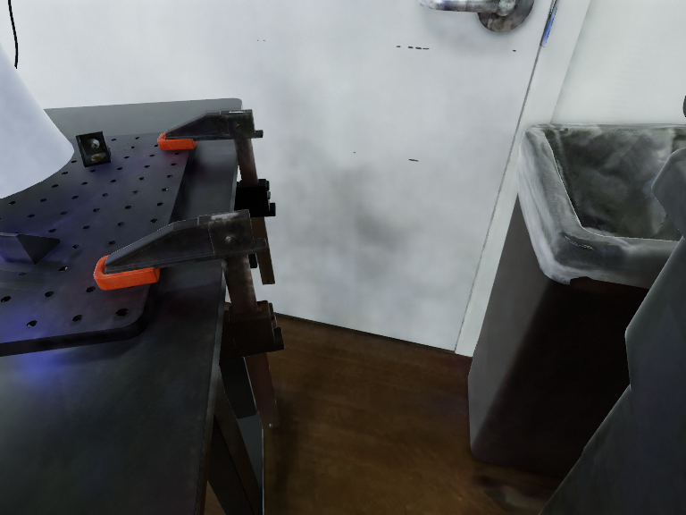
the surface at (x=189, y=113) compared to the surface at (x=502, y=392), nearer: the surface at (x=189, y=113)
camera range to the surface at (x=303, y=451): 96.4 cm
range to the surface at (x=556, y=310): 55.1 cm
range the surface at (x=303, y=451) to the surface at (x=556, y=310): 69.6 cm
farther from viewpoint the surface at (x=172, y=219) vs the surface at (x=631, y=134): the surface at (x=631, y=134)
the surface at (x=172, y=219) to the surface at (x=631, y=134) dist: 75.7 cm
